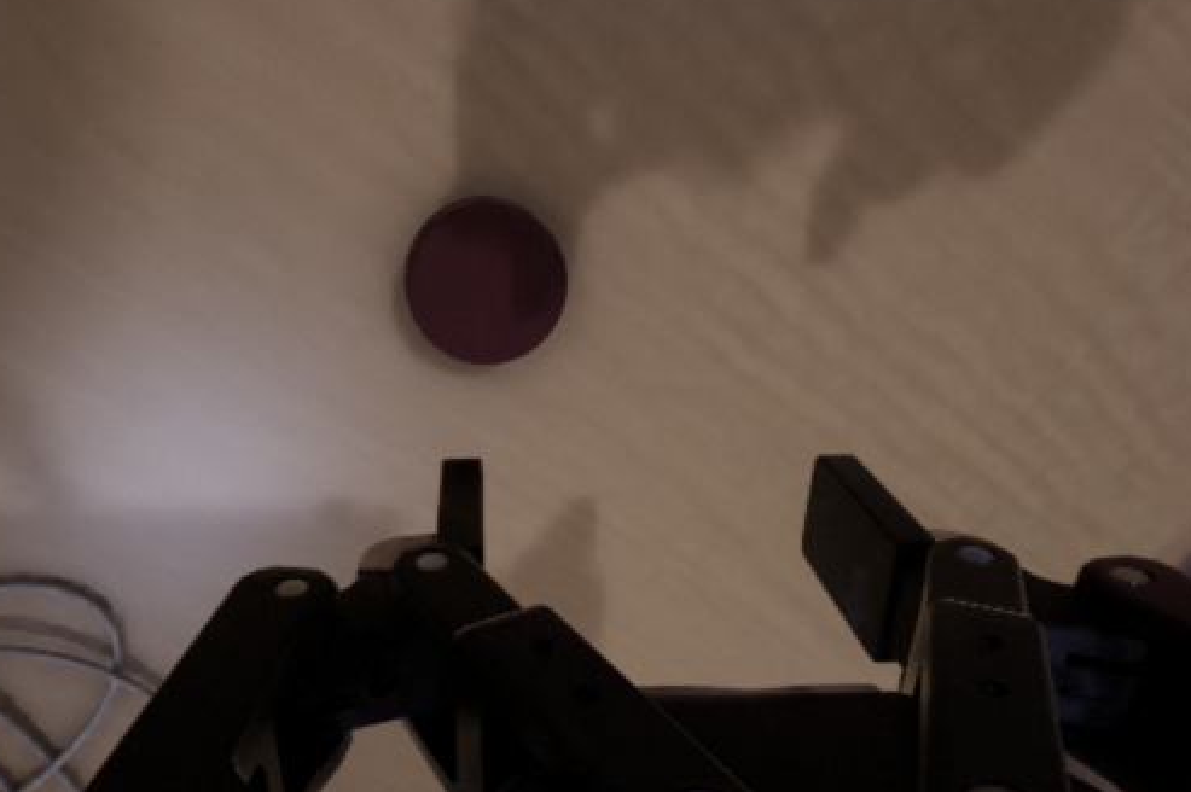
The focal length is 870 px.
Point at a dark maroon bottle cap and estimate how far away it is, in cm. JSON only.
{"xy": [501, 257], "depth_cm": 21.0}
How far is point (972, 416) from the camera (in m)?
0.26
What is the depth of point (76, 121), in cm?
19.7
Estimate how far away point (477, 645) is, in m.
0.10
